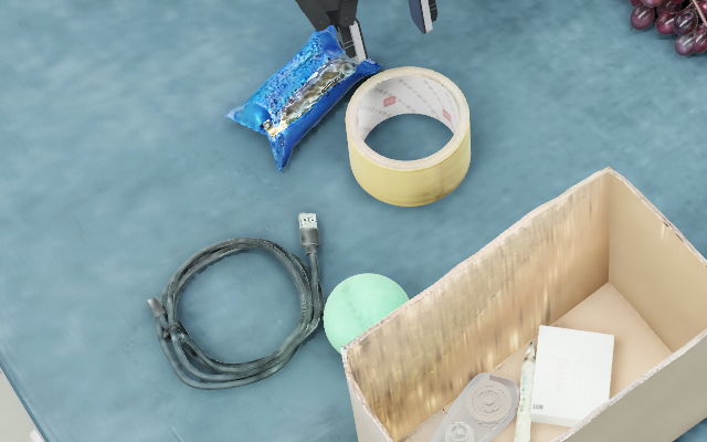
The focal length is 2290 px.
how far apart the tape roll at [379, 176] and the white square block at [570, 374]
0.21 meters
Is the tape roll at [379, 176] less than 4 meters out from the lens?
Yep
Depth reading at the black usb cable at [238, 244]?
1.68 meters
